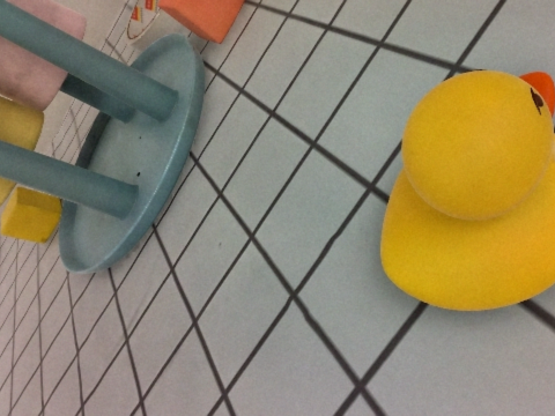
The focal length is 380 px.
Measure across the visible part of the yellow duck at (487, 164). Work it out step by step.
Physical size ~ 4.9 cm
Endpoints: (482, 309), (491, 70)
Size in pixels = sqrt((491 - 482)**2 + (309 - 70)**2) = 239 px
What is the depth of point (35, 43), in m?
0.20
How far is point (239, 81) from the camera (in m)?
0.21
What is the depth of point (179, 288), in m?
0.19
